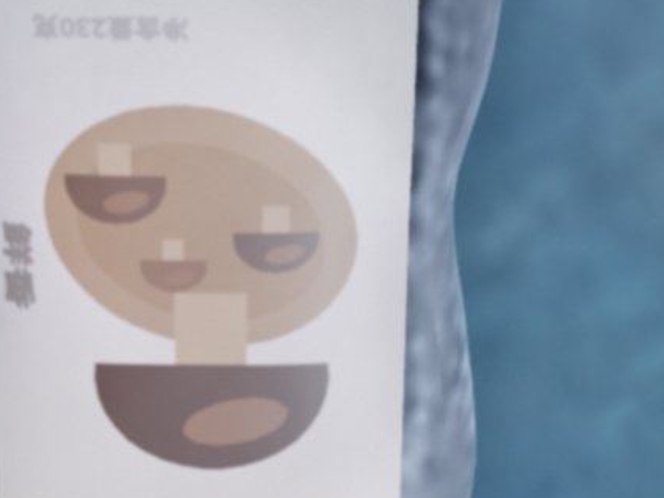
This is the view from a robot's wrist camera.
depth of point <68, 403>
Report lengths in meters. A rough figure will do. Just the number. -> 0.15
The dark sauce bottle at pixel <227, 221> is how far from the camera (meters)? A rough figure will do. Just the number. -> 0.15
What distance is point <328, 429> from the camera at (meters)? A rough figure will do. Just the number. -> 0.16
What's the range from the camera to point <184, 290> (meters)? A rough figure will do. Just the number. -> 0.15
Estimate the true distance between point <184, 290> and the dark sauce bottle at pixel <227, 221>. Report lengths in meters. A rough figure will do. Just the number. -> 0.01
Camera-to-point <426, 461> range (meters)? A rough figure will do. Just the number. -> 0.16
